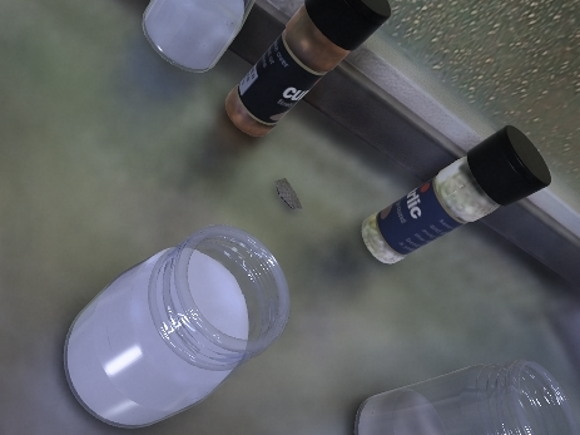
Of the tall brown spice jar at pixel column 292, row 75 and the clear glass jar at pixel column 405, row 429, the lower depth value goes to the clear glass jar.
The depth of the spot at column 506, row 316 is 429 mm.
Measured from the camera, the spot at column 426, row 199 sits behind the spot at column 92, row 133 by 71 mm.
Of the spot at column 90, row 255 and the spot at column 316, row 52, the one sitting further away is the spot at column 316, row 52.
